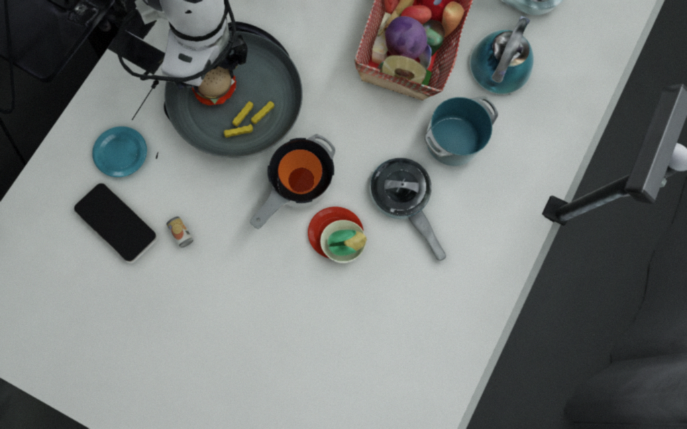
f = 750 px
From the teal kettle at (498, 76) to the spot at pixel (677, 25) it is 1.30 meters.
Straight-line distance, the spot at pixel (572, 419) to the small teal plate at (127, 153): 1.40 meters.
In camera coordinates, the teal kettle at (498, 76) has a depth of 1.41 meters.
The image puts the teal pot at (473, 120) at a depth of 1.43 meters.
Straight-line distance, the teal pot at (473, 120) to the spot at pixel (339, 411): 0.60 meters.
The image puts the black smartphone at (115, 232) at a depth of 1.34 meters.
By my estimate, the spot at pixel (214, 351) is 1.31 meters from the camera.
